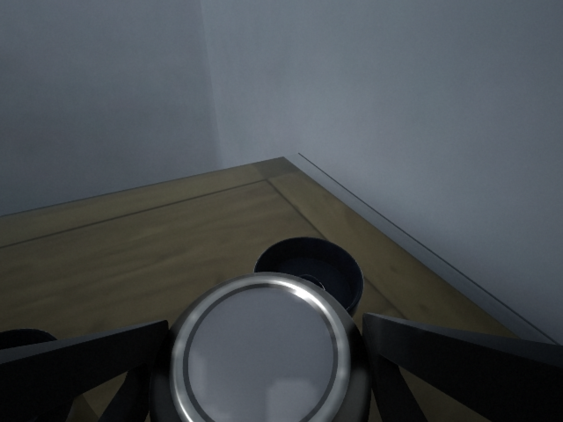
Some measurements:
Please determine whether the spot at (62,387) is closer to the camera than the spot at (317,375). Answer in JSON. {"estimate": true}
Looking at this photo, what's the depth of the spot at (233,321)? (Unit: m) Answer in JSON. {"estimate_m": 0.082}
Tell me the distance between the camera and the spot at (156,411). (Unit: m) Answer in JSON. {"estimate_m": 0.065}
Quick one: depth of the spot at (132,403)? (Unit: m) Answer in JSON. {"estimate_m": 0.070}
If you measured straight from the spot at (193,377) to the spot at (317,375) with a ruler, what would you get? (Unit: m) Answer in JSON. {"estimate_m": 0.032}
